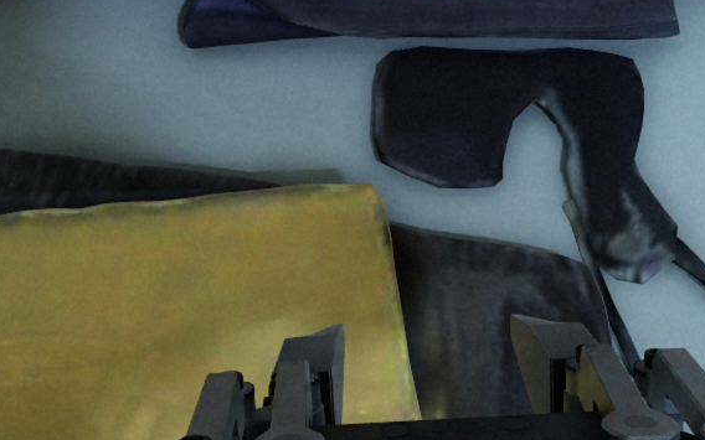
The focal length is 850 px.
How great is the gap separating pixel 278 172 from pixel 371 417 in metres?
0.11

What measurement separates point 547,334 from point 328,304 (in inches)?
3.71

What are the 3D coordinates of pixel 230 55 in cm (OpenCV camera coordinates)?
(-5.0, -6.7, 34.7)

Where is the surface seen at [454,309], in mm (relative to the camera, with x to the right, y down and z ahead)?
(34, 30, 283)

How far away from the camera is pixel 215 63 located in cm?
34.6

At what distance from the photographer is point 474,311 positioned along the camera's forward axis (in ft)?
0.93

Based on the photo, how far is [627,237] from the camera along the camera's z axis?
0.30 m

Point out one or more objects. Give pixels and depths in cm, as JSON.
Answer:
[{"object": "black bra", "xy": [464, 118], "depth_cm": 32.4}]

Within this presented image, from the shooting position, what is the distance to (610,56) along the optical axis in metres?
0.33

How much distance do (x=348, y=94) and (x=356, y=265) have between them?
89 millimetres

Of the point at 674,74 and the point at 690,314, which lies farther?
the point at 674,74

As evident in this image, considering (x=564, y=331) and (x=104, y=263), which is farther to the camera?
(x=104, y=263)

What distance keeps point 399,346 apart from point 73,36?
19.5 cm

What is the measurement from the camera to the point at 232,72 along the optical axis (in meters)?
0.34

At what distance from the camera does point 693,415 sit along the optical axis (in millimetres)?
130

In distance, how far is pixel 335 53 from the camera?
345 mm

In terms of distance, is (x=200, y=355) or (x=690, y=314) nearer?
(x=200, y=355)

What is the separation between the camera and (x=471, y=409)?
0.881 feet
